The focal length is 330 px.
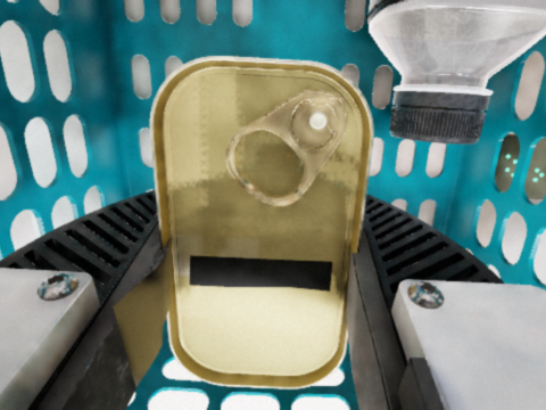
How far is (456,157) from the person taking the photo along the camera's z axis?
0.179 metres

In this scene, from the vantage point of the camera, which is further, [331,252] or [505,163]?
[505,163]

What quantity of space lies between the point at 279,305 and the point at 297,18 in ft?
0.459

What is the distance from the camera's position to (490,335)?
55 mm

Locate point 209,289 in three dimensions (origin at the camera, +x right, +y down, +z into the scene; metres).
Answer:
(-0.019, 0.026, 0.101)

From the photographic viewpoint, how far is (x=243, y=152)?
0.086m

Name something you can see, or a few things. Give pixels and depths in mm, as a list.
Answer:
- rectangular food can (238, 280): 99 mm

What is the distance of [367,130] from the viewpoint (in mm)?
80

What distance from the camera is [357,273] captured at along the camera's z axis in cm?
8.4

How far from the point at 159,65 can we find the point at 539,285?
205mm

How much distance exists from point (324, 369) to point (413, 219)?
0.058 metres

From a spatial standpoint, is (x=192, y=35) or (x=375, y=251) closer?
(x=375, y=251)

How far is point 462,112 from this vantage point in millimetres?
122

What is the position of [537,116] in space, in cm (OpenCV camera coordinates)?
(11.0, -3.7, 12.9)

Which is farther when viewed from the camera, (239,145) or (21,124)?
(21,124)

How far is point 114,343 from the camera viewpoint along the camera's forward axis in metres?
0.069

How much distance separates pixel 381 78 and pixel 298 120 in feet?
0.378

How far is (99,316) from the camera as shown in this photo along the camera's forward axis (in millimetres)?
72
